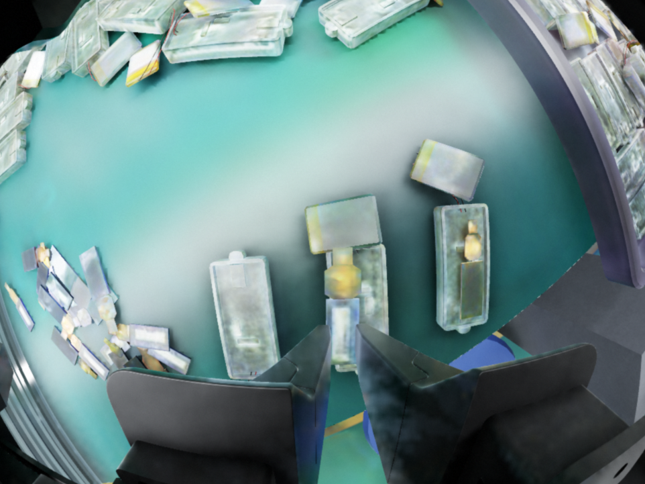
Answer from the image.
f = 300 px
(1) distance from camera to the translucent case at pixel (619, 101)? Give it in meters.
Solution: 0.107 m
(2) what depth is the small flat display at pixel (347, 315) at
Give it in meters.
Solution: 0.103 m
(3) what is distance of the spot at pixel (419, 247) to the camera
Give it in meters.
Solution: 0.135 m
(4) So how far is the small flat display at pixel (347, 315) from the translucent case at pixel (619, 101)? Give it in meters.
Solution: 0.219 m
(5) what is distance of the spot at pixel (98, 462) to the camera
Give it in meters.
Solution: 0.150 m
(6) Estimate the real-world distance between the spot at pixel (587, 68) and the spot at pixel (419, 247). Give it in meters.
Solution: 0.163 m
(7) The spot at pixel (55, 209) is how far from the camera? Give it in meters.
Solution: 0.131 m
